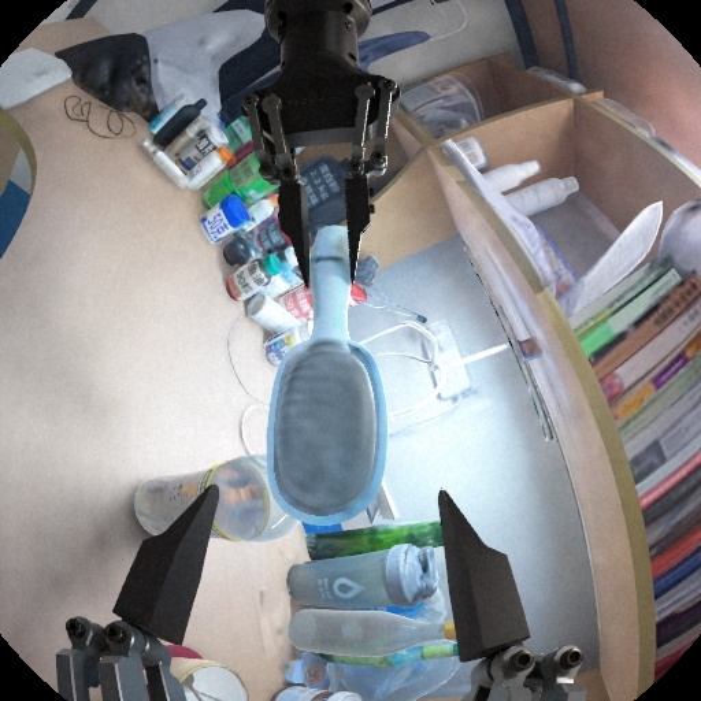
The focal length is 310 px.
<question>depth of the white paper @ 594,281</question>
<answer>Roughly 28.8 cm.</answer>
<question>Is the camera more than 30 cm away from the light blue hairbrush @ 308,449?</question>
<answer>Nope.</answer>
<question>Work out how far the spot at 633,425 is from the black cloth @ 126,86.</question>
<answer>Roughly 97.3 cm.</answer>
<question>Camera-to-black cloth @ 126,86 range?</question>
<answer>Roughly 33.9 cm.</answer>
<question>What is the distance between the camera and the spot at 631,352?</question>
<answer>Roughly 24.7 cm.</answer>
<question>Tell me whether the spot at 269,263 is closer to the camera than the clear glass bottle @ 366,627.</question>
<answer>Nope.</answer>
<question>So how far is the white paper @ 594,281 from the clear glass bottle @ 366,627?</question>
<answer>Roughly 52.3 cm.</answer>
